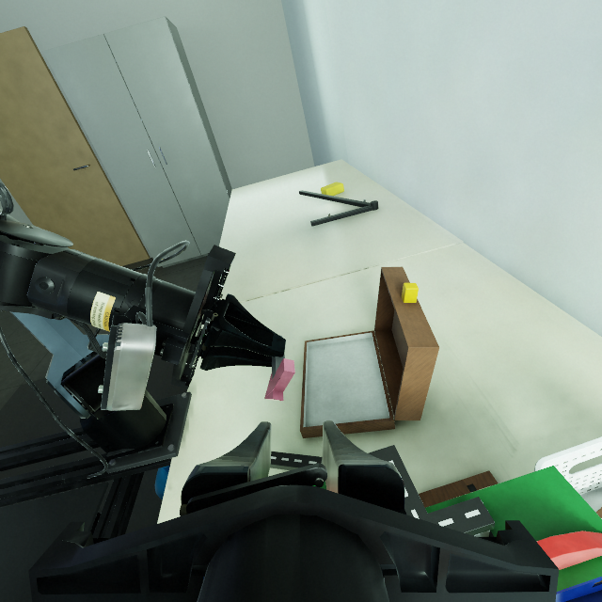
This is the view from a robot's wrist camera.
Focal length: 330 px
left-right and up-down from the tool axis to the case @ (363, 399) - 10.1 centimetres right / 11.4 centimetres down.
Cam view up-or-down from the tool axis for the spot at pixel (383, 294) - Up.
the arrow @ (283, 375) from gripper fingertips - 8.9 centimetres.
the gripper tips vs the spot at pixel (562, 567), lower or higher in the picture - Higher.
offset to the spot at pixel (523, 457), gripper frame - 27.4 centimetres right / 13.6 centimetres down / 19.3 centimetres forward.
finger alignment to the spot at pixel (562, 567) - 17.6 centimetres right / 9.7 centimetres down.
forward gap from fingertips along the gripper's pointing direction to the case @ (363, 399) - 31.1 centimetres.
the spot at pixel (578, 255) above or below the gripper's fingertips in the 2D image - Above.
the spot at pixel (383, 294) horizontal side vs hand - Right.
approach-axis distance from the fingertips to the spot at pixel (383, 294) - 39.2 centimetres.
